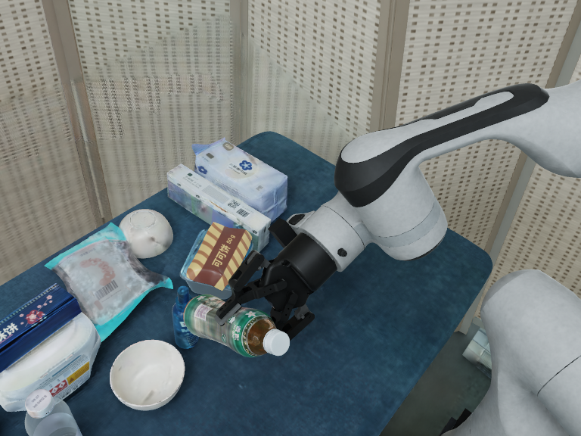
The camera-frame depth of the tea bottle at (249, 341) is 0.649 meters.
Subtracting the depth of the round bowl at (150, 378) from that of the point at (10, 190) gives 0.703 meters.
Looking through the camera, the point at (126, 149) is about 1.679 meters away.
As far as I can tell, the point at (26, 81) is 1.417 meters from the camera.
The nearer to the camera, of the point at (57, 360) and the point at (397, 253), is the point at (397, 253).
